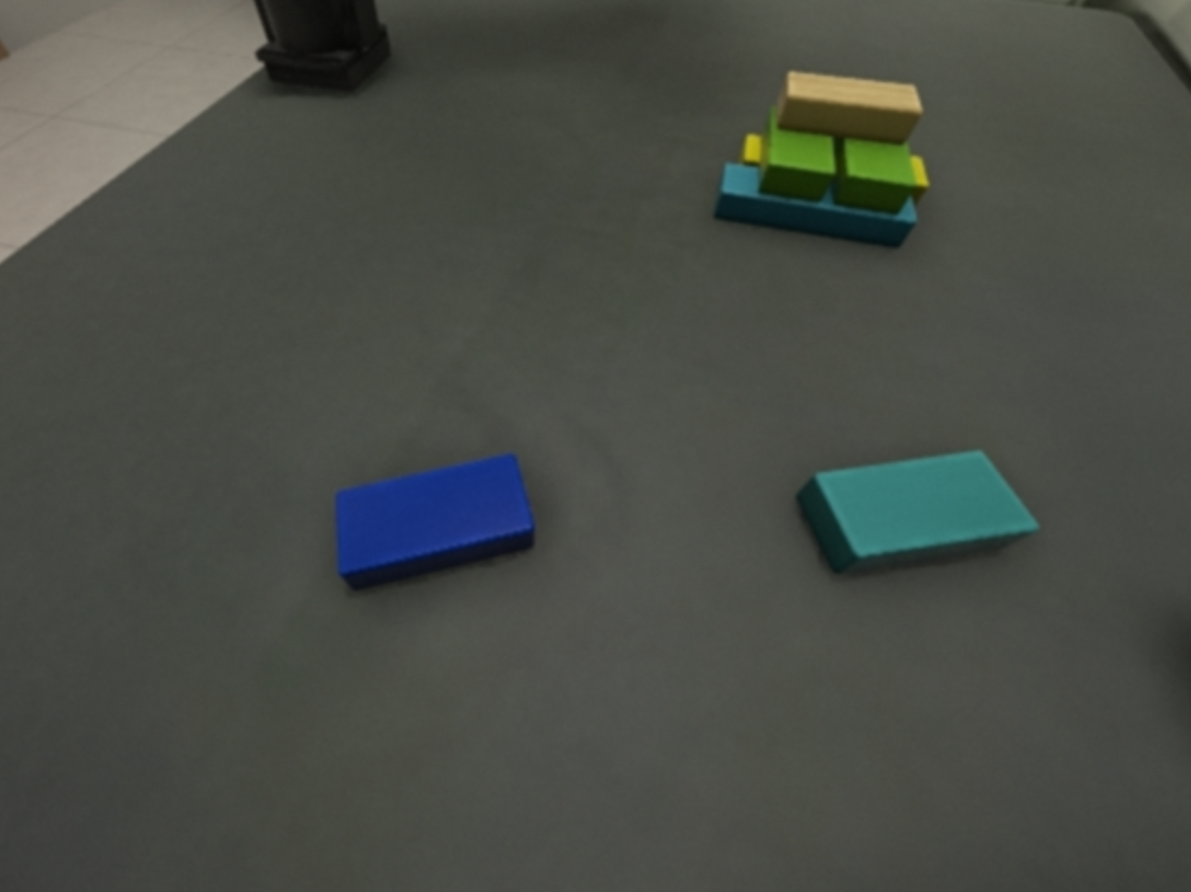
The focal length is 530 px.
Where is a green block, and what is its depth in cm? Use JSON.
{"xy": [808, 174], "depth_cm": 23.3}
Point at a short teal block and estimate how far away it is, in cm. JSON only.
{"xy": [858, 505], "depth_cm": 15.4}
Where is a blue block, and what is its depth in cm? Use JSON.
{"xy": [455, 496], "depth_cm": 15.7}
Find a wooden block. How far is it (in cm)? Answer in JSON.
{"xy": [808, 109], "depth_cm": 23.9}
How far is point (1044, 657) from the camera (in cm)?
14.5
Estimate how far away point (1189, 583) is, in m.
0.156
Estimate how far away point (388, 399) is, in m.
0.199
